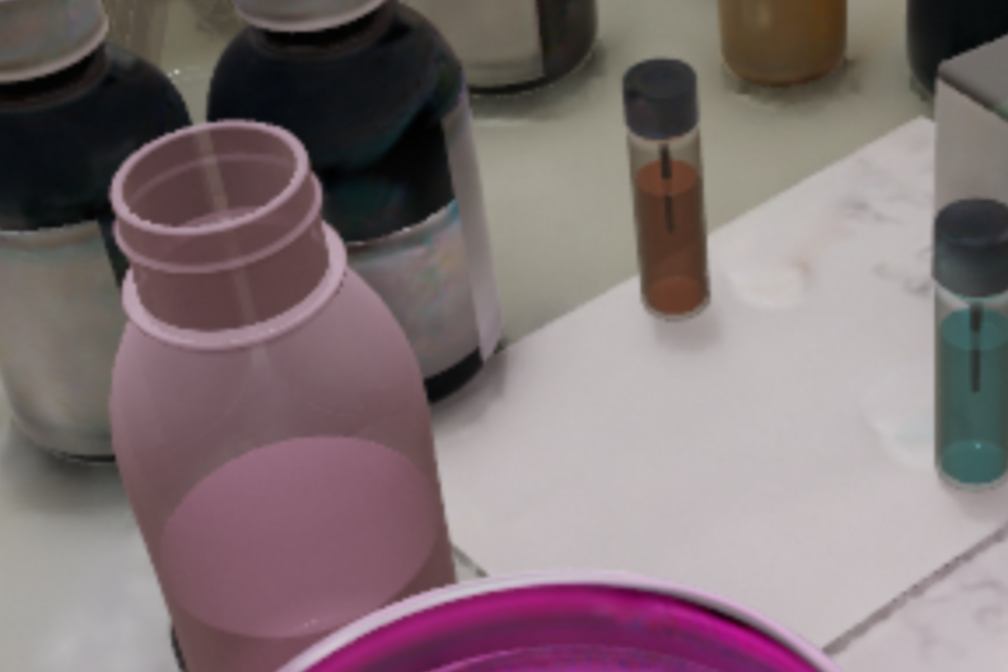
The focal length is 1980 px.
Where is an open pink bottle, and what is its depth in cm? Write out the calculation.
Location: (267, 446)
Opposite edges: (115, 460), (419, 368)
Apparent size = √((419 - 115)² + (460 - 368)²) = 318 px
Actual size ≈ 4.5 cm
Depth = focal length · actual size / apparent size = 1980 · 4.5 / 318 = 28.0 cm
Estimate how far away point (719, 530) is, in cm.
35.6
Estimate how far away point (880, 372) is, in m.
0.39
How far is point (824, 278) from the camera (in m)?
0.41
